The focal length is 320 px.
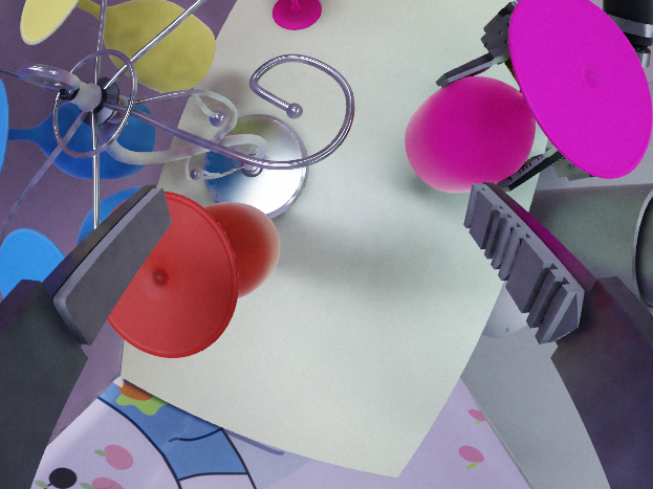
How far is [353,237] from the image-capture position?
437 mm

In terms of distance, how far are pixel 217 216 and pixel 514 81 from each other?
475mm

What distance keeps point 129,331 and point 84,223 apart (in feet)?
0.435

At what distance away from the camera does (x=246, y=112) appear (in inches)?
16.60

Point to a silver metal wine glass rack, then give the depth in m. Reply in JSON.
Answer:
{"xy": [240, 172], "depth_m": 0.413}

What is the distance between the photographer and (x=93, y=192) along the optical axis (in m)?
0.126

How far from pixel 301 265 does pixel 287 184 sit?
111 mm

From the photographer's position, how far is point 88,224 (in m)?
0.198

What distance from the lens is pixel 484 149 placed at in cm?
15.6

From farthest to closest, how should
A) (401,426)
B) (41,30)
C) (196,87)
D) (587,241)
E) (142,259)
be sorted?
1. (401,426)
2. (196,87)
3. (587,241)
4. (41,30)
5. (142,259)

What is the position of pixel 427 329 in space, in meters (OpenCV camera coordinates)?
(0.147, 0.124, 0.448)

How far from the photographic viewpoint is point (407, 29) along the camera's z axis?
400mm

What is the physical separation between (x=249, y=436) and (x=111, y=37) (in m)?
0.574

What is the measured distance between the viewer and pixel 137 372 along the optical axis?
1.555 ft

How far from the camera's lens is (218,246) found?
0.421 ft

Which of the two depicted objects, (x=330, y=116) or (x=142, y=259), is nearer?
(x=142, y=259)

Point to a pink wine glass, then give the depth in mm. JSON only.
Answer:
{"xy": [586, 103], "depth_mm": 80}

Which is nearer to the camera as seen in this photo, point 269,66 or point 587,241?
point 269,66

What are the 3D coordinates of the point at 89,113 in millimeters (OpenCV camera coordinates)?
(-116, -64, 121)
